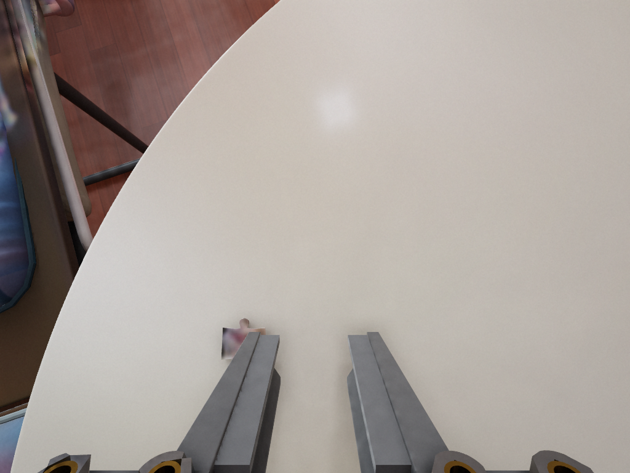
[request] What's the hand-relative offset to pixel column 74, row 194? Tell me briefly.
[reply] Move 0.319 m to the left, 0.053 m up and 0.298 m forward.
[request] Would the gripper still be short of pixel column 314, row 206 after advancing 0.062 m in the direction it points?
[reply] No
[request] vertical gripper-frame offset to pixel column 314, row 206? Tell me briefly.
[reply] It's 0.057 m up.
